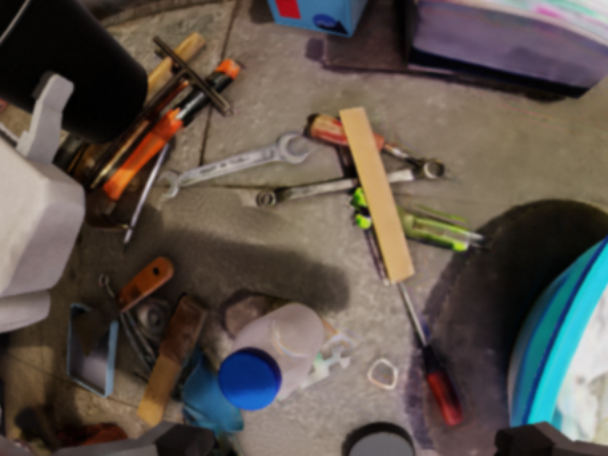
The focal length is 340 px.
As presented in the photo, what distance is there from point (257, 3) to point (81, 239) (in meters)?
0.431

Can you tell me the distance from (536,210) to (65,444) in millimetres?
789

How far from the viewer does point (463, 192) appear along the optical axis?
0.362 metres

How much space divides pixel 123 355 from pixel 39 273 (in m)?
0.321

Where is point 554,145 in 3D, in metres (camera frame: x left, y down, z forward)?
(-0.315, -0.112, 0.348)

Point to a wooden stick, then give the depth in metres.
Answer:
[398, 259], 0.354 metres

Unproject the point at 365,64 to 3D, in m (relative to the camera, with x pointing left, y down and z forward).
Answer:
(-0.073, -0.209, 0.398)

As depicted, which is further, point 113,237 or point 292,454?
point 113,237

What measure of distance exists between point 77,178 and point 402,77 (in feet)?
1.517

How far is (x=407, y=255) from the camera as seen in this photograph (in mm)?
354

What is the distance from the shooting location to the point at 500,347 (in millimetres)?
334

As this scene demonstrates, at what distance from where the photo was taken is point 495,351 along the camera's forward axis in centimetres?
33.4

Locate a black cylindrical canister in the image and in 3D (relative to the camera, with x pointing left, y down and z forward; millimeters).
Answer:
[28, 33], at (146, -101, 119)

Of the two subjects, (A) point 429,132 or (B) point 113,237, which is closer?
(A) point 429,132

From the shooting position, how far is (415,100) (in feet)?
1.256

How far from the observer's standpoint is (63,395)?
0.424 metres

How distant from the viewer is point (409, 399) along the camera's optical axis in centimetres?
34.5

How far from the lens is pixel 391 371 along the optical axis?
0.353 metres

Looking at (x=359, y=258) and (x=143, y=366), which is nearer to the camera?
(x=359, y=258)

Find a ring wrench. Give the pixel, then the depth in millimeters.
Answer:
[334,188], 375 millimeters
